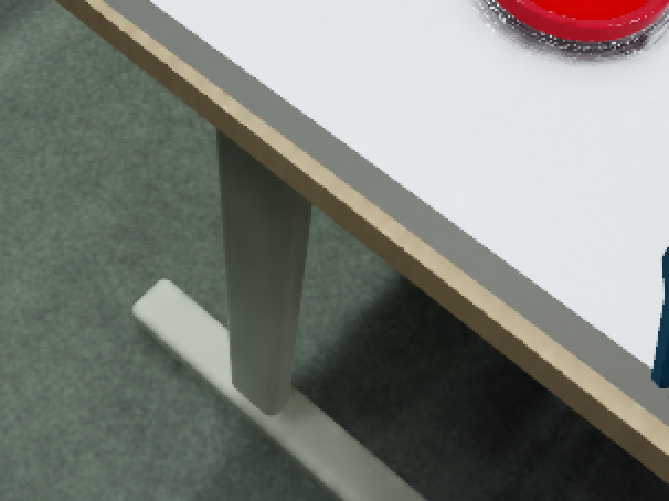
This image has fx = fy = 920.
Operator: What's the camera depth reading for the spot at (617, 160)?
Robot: 0.33 m
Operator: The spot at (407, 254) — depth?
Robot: 0.34 m
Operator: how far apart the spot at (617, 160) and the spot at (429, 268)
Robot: 0.08 m
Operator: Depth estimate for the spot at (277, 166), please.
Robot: 0.36 m
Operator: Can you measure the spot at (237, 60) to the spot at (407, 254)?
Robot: 0.09 m
